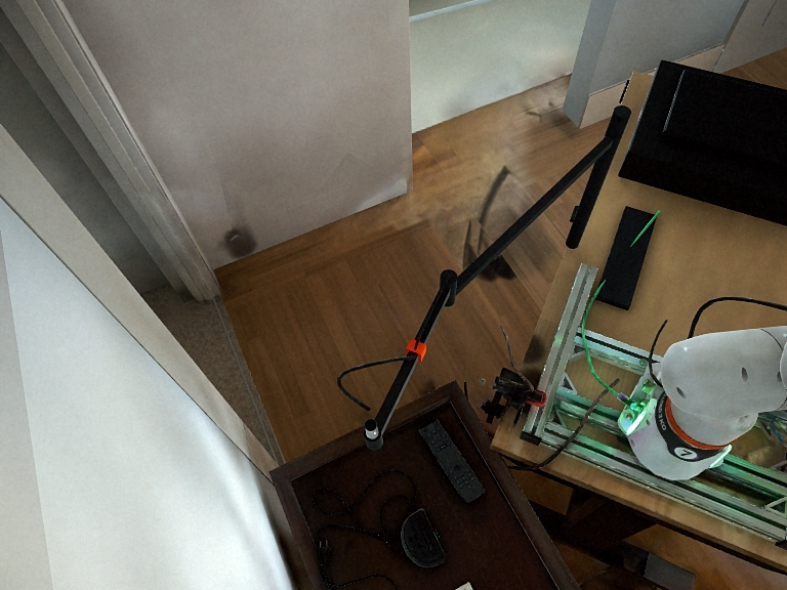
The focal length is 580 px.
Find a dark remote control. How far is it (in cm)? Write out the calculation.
Pixel: (437, 431)
Edges: (426, 422), (476, 498)
Apparent size = √((476 - 426)² + (498 - 422)²) = 91 px
Physical size ≈ 17.8 cm
Distance = focal length × physical size / apparent size = 580 × 17.8 / 91 = 113.5 cm
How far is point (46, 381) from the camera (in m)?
0.428
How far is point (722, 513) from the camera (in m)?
1.014
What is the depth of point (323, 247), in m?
2.269
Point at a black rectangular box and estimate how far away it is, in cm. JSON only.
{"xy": [721, 116], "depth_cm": 138.8}
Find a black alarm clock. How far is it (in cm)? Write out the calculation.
Pixel: (414, 539)
Edges: (403, 549), (437, 532)
Apparent size = √((437 - 403)² + (549 - 532)²) = 38 px
Physical size ≈ 7.0 cm
Distance = focal length × physical size / apparent size = 580 × 7.0 / 38 = 106.8 cm
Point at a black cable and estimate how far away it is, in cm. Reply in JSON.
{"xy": [322, 550], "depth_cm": 108.2}
